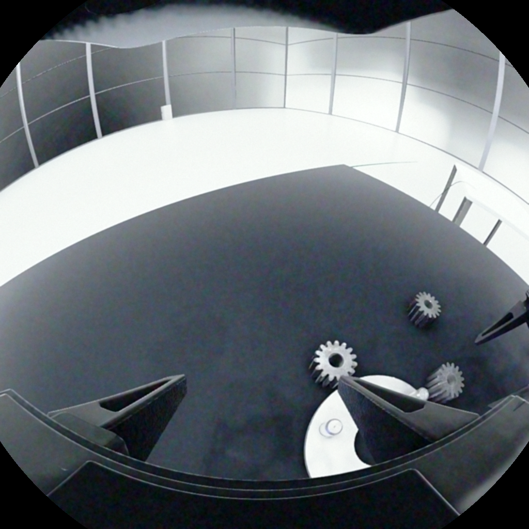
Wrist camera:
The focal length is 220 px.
**Question:** the move, not forward, that aims the claw at the spot at (x=488, y=298) (millimetres)? Digits only. Count right and down as positive.
**Answer:** [418, -13]

**Question:** Does aligning the hand with the silver gear at (x=335, y=355) involve moving right? Reply YES or NO.
**Answer:** YES.

**Question:** to get to the spot at (x=314, y=448), which way does the gripper go and how far on each axis
Report lengths in millimetres. Digits only. Count right and down and forward as positive.
**Answer:** [44, 90, 53]

